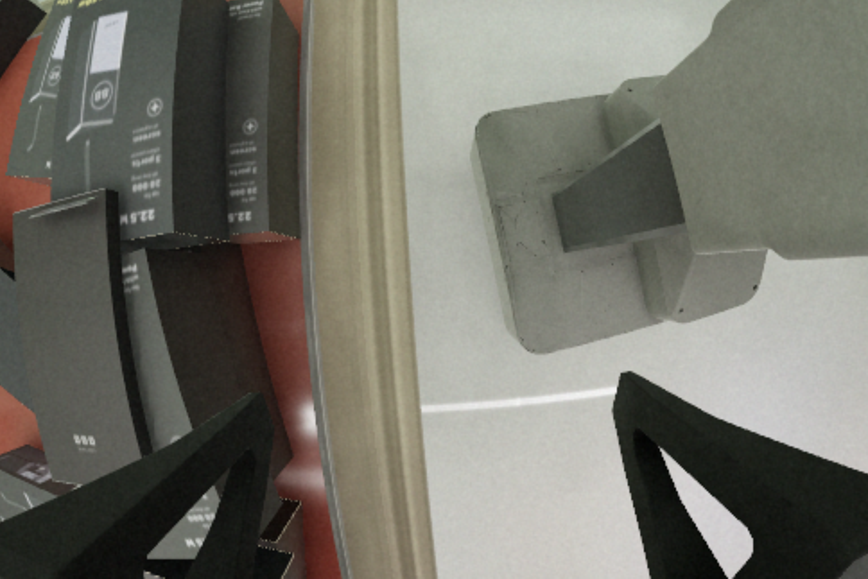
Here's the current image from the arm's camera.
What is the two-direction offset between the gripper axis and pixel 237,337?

The in-plane displacement from the gripper axis to pixel 237,337 amounts to 0.146 metres to the left and 0.107 metres down.

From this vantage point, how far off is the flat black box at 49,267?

The depth is 0.198 metres.

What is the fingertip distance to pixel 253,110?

0.257 metres.

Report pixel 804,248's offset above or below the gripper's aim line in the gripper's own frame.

For the arm to point straight at pixel 804,248, its up/down shift in the gripper's frame is 0.022 metres down.

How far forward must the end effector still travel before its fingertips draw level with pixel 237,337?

About 0.173 metres.

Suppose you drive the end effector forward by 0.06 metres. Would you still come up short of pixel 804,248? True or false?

true

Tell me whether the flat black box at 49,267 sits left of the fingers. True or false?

true

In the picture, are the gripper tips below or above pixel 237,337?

In the picture, the gripper tips are below pixel 237,337.

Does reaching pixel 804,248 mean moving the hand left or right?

Should be right.

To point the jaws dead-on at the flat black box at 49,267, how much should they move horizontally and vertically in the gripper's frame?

The gripper should go 0.224 metres to the left and 0.013 metres down.

